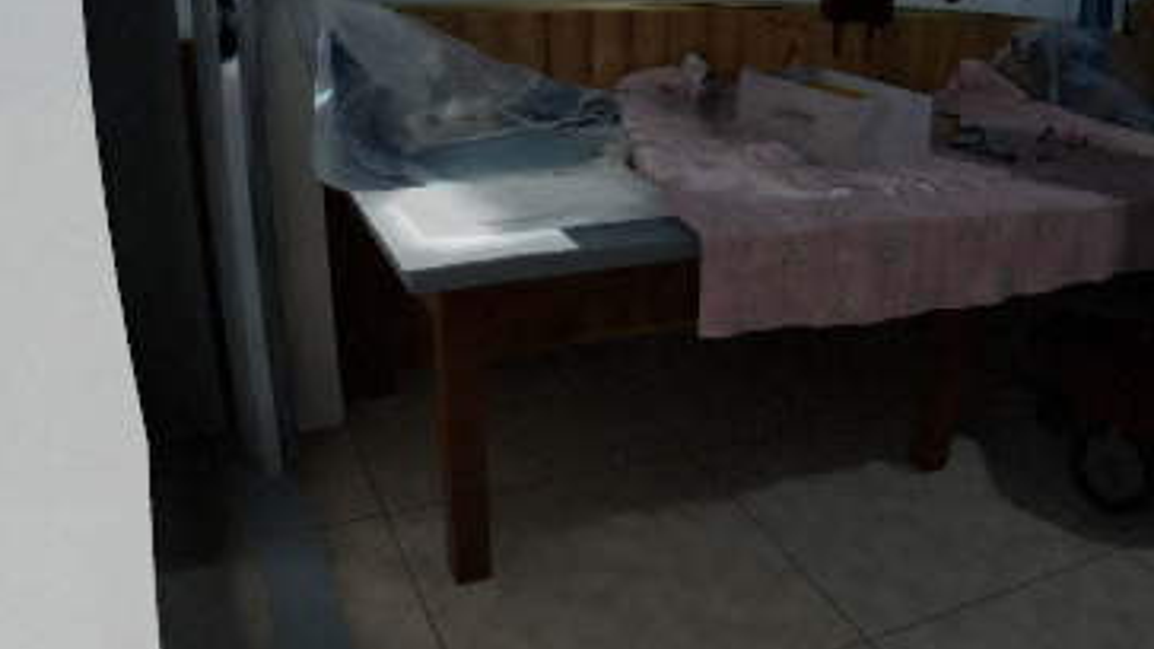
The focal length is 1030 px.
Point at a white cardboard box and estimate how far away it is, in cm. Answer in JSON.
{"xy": [837, 135], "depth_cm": 176.7}
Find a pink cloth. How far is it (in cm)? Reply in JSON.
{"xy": [799, 252], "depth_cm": 149.9}
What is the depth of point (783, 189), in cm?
164.7
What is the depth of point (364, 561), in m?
1.66
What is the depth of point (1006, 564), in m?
1.69
